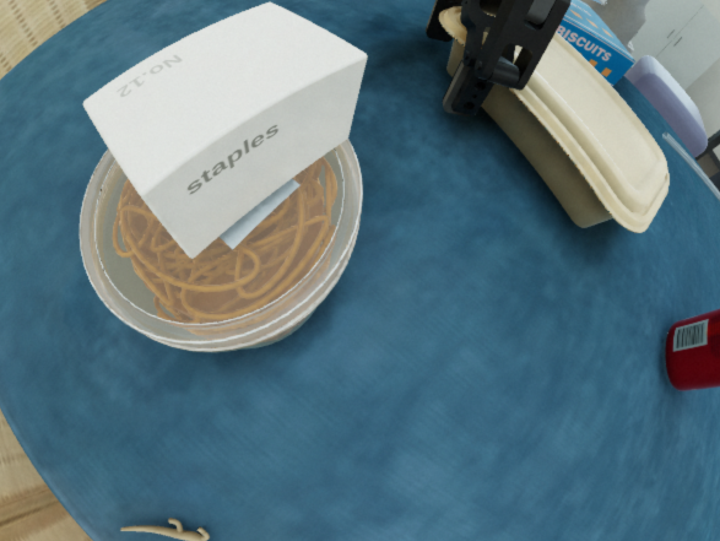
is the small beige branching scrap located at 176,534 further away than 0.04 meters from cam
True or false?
True
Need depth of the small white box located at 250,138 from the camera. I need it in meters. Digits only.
0.06
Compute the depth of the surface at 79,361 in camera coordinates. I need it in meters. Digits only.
0.11
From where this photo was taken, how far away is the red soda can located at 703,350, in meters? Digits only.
0.13
